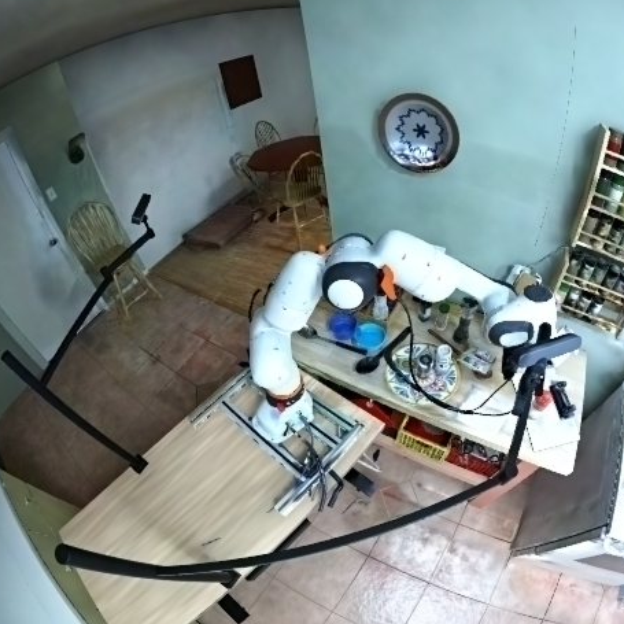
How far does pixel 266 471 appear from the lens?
3.362ft

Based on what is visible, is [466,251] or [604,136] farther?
[466,251]

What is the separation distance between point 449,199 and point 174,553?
1482 millimetres

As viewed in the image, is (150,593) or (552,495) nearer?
(150,593)

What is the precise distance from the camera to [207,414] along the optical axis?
3.845 feet

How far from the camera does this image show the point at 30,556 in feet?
2.328

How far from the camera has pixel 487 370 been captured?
104.6 cm

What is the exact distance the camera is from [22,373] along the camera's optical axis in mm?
613

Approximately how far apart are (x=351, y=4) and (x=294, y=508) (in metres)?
1.547

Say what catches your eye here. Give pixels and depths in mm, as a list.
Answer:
- small black holder [565, 412]: 876 mm
- white board [557, 434]: 870 mm

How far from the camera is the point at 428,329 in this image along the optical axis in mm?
1251

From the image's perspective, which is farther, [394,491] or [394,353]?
[394,491]

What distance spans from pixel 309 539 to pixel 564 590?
150.3cm

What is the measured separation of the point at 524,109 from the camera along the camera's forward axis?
69.4 centimetres

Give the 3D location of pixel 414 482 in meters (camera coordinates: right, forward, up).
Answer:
(0.577, 1.682, -0.954)

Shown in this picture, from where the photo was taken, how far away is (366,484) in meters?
1.634

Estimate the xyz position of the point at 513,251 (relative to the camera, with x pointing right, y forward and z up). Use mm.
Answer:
(701, 1026, 212)

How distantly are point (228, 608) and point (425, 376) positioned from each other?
4.995ft
